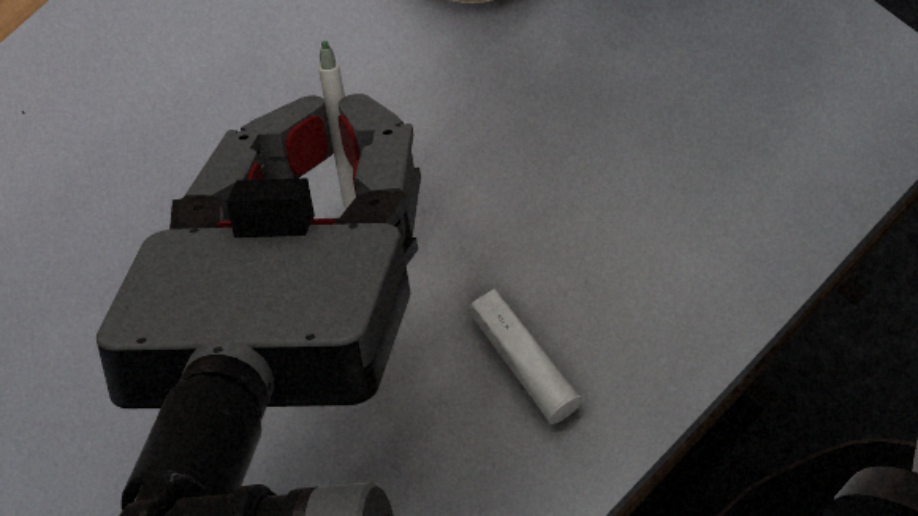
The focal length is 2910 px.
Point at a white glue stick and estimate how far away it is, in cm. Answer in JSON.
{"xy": [497, 312], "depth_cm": 177.9}
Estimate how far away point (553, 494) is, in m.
1.745
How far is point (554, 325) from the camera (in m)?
1.797
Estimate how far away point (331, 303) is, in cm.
149.8
